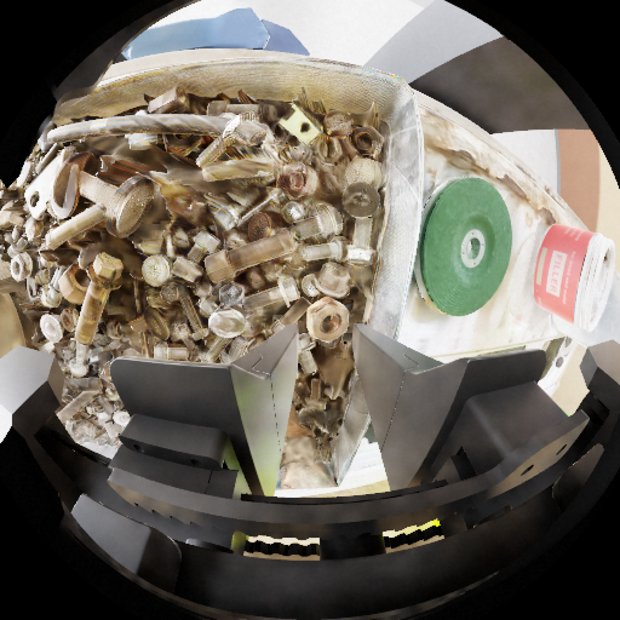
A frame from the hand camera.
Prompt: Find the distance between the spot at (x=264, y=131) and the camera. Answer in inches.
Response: 2.7 inches

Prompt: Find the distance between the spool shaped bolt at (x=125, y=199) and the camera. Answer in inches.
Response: 2.4 inches

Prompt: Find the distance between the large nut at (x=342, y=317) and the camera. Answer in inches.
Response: 4.5 inches

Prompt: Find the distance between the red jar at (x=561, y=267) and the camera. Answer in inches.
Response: 5.5 inches

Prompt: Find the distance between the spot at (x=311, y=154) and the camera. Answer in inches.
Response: 3.7 inches

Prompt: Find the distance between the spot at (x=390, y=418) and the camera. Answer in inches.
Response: 2.6 inches

